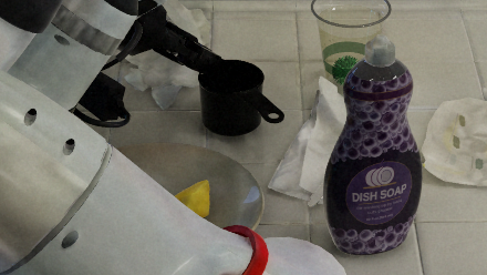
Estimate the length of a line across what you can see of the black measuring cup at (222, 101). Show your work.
True size ≈ 7.7 cm
Opposite edges: (200, 109), (263, 87)
Size in the image = sqrt((263 - 200)^2 + (109 - 87)^2) = 67 px
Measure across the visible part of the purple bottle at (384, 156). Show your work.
True size ≈ 9.1 cm
Opposite edges: (330, 156), (420, 156)
Size in the image = 420 - 330 = 90 px
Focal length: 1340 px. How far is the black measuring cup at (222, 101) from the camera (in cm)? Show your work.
Distance = focal length * true size / size in the image = 1340 * 7.7 / 67 = 154.0 cm
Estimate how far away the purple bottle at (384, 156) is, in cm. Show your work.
Distance = focal length * true size / size in the image = 1340 * 9.1 / 90 = 135.5 cm
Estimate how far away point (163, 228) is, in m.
0.836
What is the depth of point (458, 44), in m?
1.733
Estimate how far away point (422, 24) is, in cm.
177.4
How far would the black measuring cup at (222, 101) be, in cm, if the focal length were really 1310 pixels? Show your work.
Distance = focal length * true size / size in the image = 1310 * 7.7 / 67 = 150.6 cm
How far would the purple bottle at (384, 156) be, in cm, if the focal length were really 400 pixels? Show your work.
Distance = focal length * true size / size in the image = 400 * 9.1 / 90 = 40.4 cm
